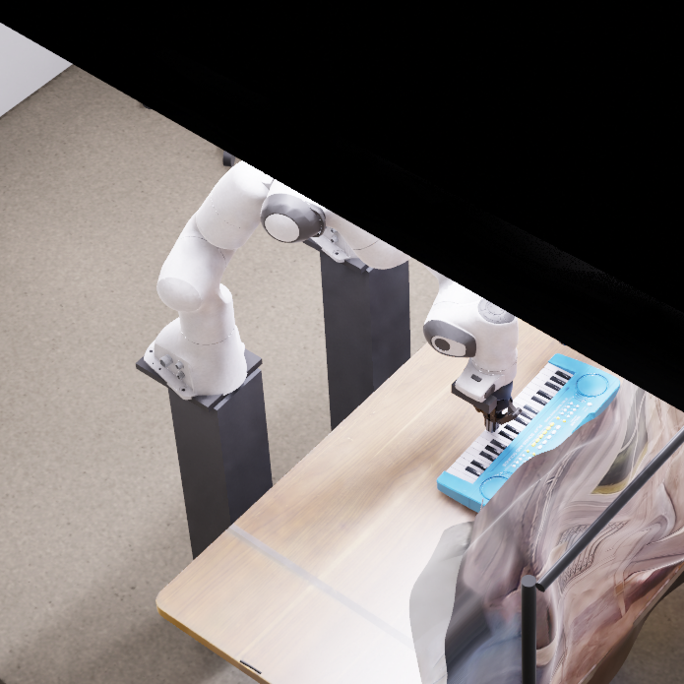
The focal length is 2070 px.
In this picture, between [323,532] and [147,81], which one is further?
[323,532]

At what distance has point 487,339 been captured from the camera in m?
3.880

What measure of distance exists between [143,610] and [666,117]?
2857mm

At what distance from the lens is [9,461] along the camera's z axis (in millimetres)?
5313

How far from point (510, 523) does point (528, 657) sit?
20.7 cm

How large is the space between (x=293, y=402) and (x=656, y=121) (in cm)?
308.1

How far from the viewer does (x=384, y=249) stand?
3.801 metres

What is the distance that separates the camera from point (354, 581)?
3.939m

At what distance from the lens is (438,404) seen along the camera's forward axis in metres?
4.236

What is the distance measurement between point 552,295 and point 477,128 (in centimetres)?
27.5

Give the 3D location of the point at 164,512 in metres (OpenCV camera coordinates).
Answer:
(-0.442, 0.425, 5.179)

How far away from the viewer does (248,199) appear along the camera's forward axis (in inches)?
150.82

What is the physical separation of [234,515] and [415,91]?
7.203 feet

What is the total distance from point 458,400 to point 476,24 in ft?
5.840

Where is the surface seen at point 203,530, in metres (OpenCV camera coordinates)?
(-0.310, 0.422, 4.635)

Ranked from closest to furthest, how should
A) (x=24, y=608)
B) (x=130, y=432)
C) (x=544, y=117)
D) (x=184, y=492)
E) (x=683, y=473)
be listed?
(x=544, y=117)
(x=683, y=473)
(x=184, y=492)
(x=24, y=608)
(x=130, y=432)

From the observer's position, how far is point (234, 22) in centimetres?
255.7

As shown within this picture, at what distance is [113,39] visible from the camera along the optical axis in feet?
8.360

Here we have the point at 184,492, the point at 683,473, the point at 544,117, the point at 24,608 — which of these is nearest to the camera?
the point at 544,117

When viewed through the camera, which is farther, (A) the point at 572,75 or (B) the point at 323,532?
(B) the point at 323,532

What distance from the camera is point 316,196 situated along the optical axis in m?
2.426

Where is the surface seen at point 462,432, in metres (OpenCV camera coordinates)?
(0.242, 0.182, 4.181)

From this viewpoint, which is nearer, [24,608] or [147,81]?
[147,81]
